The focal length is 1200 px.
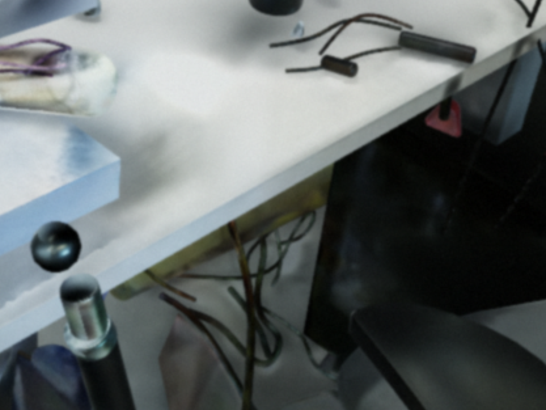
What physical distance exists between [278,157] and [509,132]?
2.460ft

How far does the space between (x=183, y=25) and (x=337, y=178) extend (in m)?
0.727

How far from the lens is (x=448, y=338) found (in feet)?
2.577

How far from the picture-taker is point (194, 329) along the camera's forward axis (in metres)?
1.822

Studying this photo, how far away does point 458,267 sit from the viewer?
60.12 inches

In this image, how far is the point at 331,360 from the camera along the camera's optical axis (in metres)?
1.774

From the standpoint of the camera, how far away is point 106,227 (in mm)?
739

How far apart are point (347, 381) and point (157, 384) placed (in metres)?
0.685

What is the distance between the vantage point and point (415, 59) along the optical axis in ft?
3.038

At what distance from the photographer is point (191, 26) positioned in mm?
928

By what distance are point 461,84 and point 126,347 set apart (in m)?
0.968

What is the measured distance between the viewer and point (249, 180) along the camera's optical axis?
2.593 feet

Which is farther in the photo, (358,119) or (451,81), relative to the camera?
(451,81)

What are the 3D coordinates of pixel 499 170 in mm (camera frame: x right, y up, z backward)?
(270, 41, -1451)

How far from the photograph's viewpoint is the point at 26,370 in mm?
1215

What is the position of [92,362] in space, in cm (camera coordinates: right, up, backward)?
(-6.2, -5.4, -40.6)

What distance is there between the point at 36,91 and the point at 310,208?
4.038 ft

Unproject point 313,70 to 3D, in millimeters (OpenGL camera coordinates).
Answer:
(30, 100, -890)

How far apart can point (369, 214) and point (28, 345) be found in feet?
1.684
